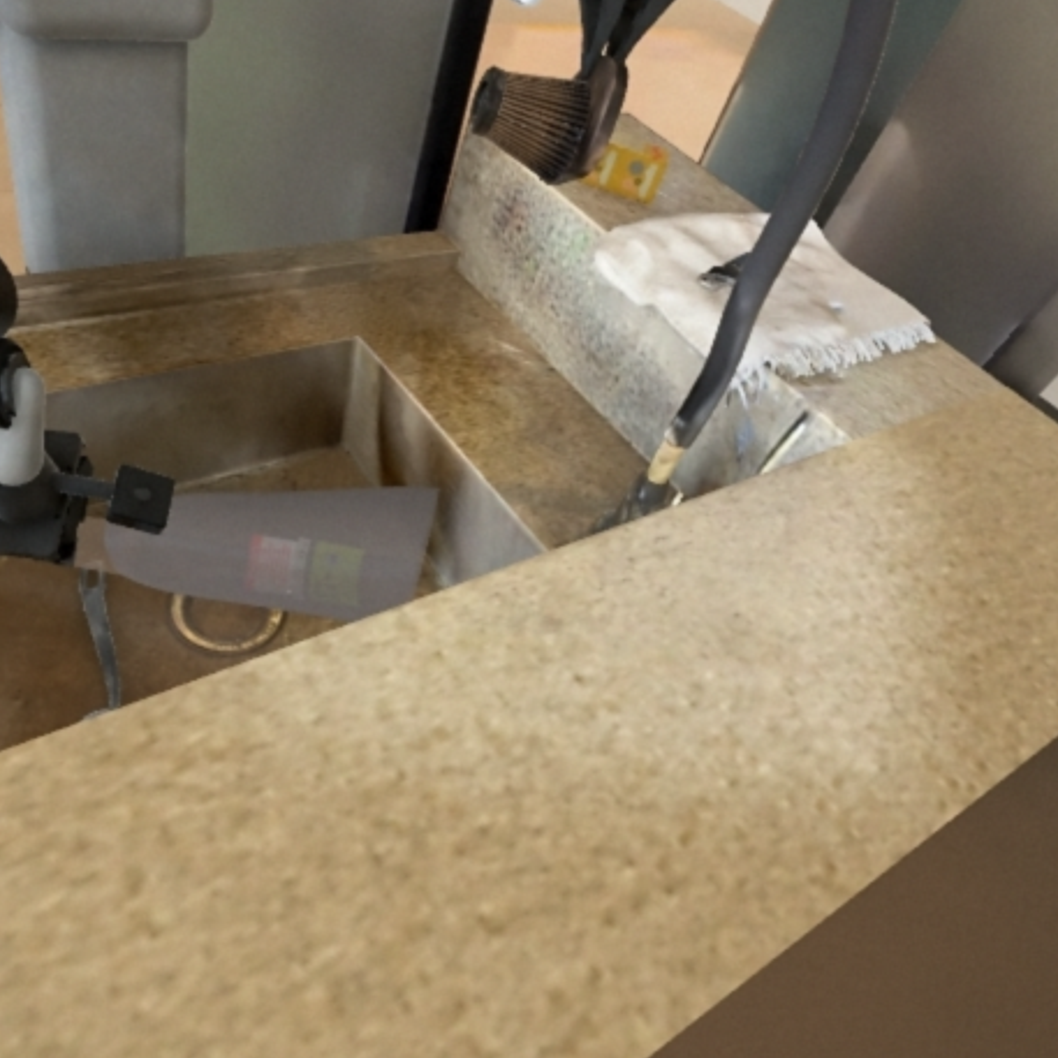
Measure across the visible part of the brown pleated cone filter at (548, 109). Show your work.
Real size ~ 10.8 cm
Endpoints: (479, 83), (613, 133)
Size in pixels = sqrt((613 - 479)**2 + (133 - 83)**2) = 143 px
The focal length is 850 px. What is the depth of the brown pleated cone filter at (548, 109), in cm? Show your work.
Depth = focal length * real size / size in pixels = 850 * 10.8 / 143 = 64.2 cm
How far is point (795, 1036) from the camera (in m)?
1.534
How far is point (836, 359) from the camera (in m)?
0.702
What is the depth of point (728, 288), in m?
0.732
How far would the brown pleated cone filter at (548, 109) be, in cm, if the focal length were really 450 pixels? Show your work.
Depth = focal length * real size / size in pixels = 450 * 10.8 / 143 = 34.0 cm
